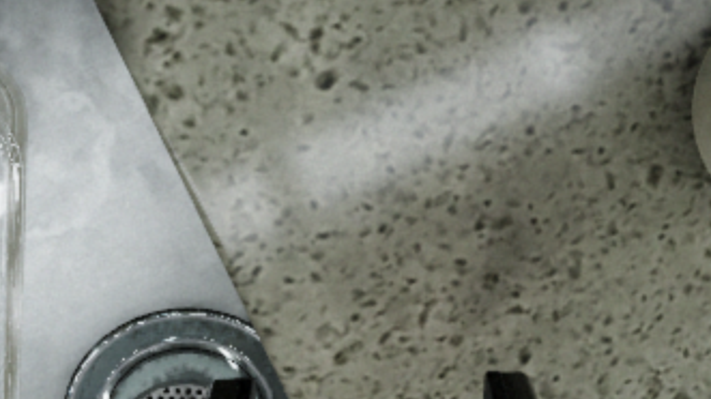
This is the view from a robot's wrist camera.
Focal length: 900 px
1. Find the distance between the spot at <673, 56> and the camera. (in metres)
0.251 metres
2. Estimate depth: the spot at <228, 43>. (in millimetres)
232 millimetres
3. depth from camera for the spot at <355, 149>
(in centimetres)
24.7 centimetres
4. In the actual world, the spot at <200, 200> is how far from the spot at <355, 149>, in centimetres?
4.4 centimetres
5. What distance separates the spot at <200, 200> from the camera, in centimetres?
24.6 centimetres
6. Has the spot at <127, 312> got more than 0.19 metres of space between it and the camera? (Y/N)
Y
